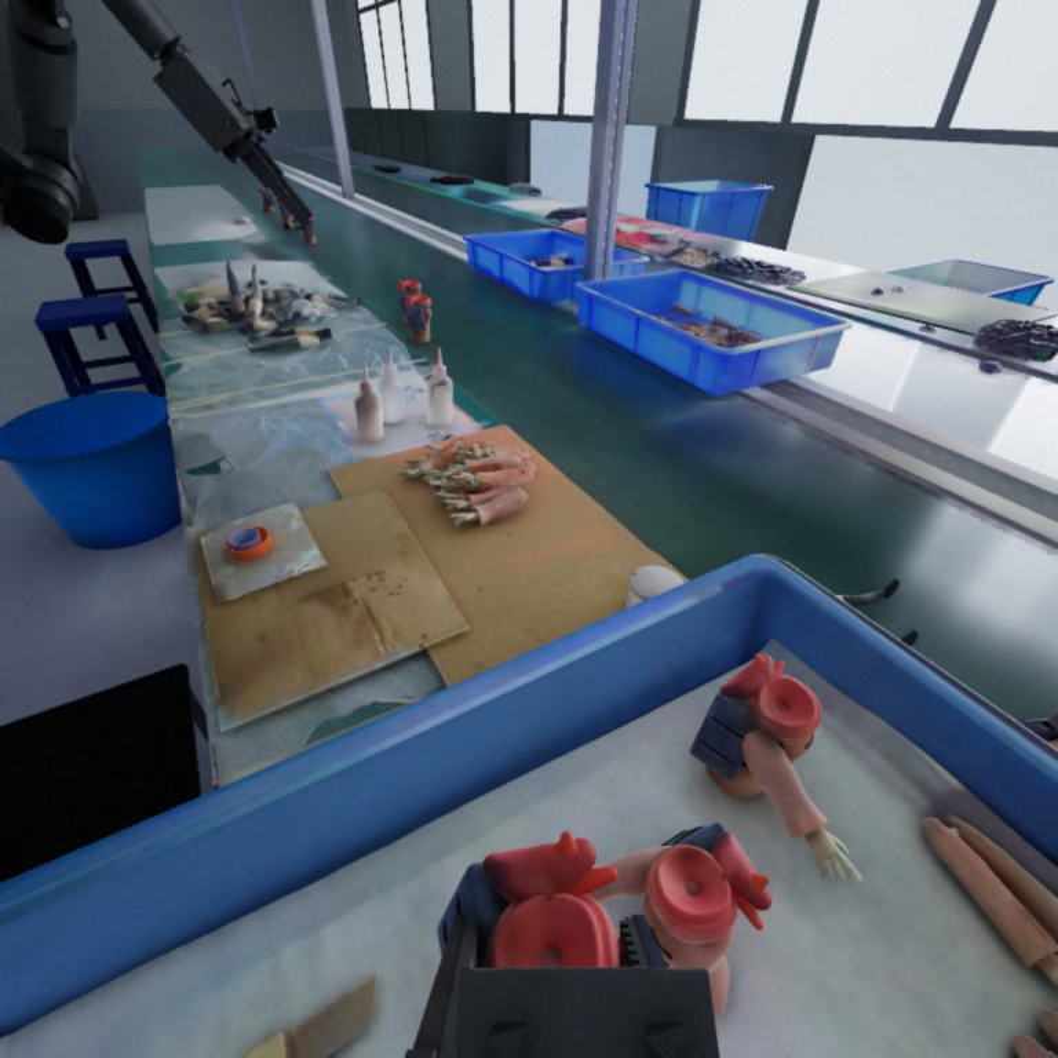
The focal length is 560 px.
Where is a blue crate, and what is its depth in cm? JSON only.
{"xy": [615, 318], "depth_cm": 101.3}
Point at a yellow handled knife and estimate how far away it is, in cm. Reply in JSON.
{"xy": [295, 1044], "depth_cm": 24.0}
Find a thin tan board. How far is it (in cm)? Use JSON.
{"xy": [251, 672], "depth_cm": 41.8}
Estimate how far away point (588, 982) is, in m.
0.060
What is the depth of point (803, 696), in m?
0.297
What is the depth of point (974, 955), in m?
0.270
